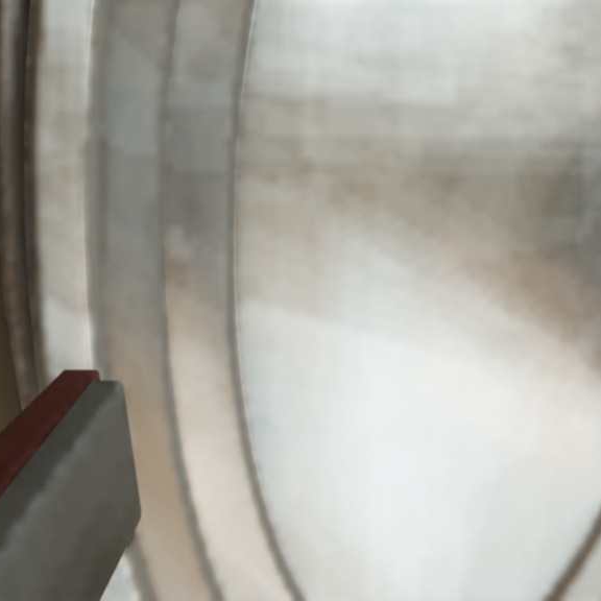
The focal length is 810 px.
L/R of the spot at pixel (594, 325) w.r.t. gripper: right
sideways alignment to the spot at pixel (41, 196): left 5 cm
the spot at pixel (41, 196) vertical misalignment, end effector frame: up 2 cm
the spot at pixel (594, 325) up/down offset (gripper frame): down 6 cm
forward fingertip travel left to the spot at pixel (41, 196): 5 cm
